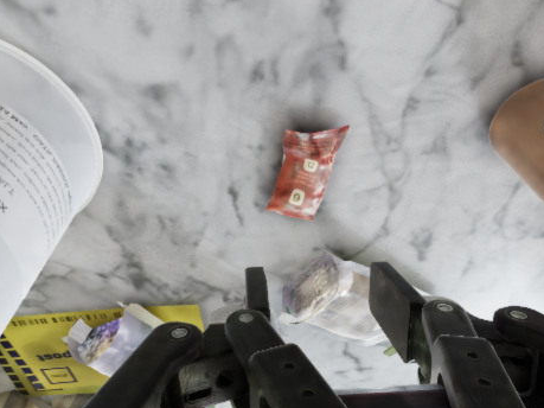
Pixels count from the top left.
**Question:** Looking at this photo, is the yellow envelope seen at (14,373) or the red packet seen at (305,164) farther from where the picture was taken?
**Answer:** the yellow envelope

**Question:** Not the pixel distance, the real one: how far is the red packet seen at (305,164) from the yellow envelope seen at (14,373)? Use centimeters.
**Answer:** 30.3 centimetres

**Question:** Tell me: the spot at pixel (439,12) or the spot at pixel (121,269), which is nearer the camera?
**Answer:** the spot at pixel (439,12)

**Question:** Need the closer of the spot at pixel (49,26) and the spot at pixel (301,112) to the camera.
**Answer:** the spot at pixel (49,26)

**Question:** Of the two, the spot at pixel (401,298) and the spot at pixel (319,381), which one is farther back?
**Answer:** the spot at pixel (401,298)

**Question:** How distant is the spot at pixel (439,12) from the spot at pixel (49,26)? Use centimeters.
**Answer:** 17.1 centimetres

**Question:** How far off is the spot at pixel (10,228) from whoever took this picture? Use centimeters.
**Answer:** 14.0 centimetres

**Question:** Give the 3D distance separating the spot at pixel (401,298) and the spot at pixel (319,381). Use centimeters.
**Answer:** 6.2 centimetres

